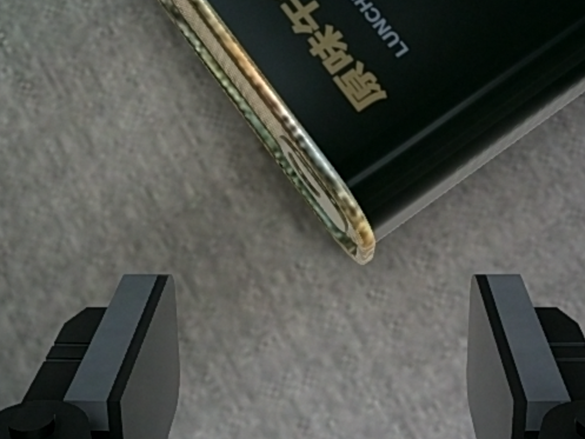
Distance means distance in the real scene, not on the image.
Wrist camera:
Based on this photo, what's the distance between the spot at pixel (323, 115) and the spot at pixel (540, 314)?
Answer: About 8.7cm
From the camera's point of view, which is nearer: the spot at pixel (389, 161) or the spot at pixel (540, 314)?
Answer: The spot at pixel (540, 314)
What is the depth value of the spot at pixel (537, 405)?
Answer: About 12.3cm
